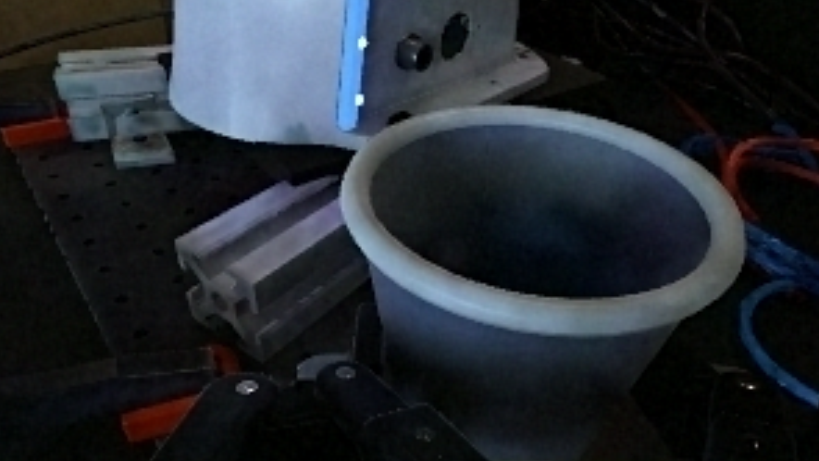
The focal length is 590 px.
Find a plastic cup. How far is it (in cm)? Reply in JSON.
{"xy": [548, 317], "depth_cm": 9.9}
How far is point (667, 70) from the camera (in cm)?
57.0
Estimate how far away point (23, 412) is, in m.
0.188
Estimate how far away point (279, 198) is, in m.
0.254
